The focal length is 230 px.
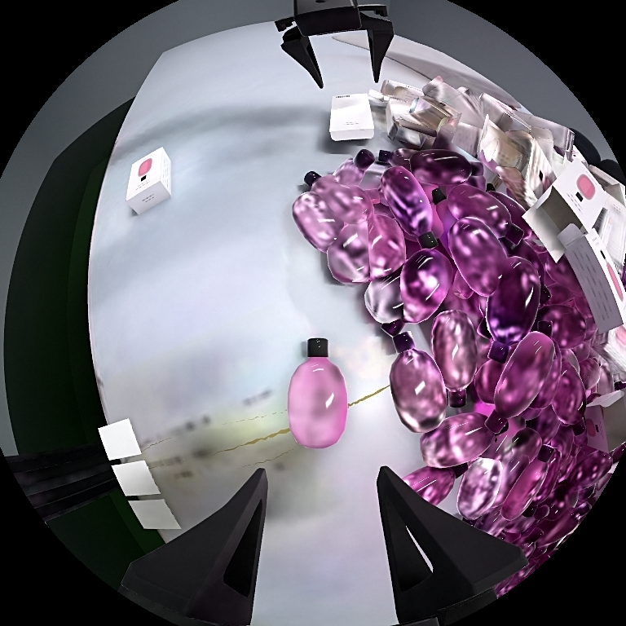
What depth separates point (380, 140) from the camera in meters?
0.229

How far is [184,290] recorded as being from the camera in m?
0.180

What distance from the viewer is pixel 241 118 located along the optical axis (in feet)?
0.810

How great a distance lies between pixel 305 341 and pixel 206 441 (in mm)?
111

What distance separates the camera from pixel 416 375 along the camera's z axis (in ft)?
0.465

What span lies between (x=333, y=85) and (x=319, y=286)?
0.403 metres

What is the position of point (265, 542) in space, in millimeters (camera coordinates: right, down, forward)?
(-40, 192, 126)

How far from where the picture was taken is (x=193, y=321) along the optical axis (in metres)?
0.173

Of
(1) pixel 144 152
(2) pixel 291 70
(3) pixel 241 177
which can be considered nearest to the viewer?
(3) pixel 241 177

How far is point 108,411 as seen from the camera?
15.1cm

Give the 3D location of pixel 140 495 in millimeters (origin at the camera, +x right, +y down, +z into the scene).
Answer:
(-162, 171, 129)

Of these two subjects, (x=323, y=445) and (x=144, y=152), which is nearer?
(x=323, y=445)

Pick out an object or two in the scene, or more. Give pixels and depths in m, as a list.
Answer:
- pink bottle (314, 410): 0.137 m

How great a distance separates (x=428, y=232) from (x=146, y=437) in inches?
11.38

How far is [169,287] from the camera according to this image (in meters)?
0.181

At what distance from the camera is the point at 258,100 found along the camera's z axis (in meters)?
0.263

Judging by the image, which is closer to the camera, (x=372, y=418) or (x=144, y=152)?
(x=372, y=418)

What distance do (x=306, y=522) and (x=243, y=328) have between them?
0.541 feet
